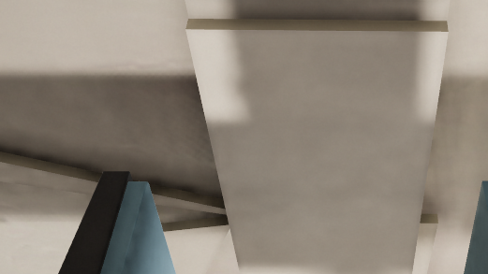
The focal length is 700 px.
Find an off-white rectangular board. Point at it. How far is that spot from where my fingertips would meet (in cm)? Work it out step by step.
Where the fingertips would meet: at (316, 234), depth ≈ 12.1 cm
Off-white rectangular board: at (206, 6), depth ≈ 9.6 cm
Ahead = object depth - fingertip depth = 9.6 - 12.1 = -2.5 cm
Right of the fingertips ≈ -1.4 cm
Down from the fingertips ≈ -3.4 cm
Total distance = sqrt(ahead^2 + right^2 + down^2) = sqrt((-2.5)^2 + (-1.4)^2 + (-3.4)^2) = 4.4 cm
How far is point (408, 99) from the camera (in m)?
0.106
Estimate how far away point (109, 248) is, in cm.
10.1
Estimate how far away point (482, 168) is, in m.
0.140
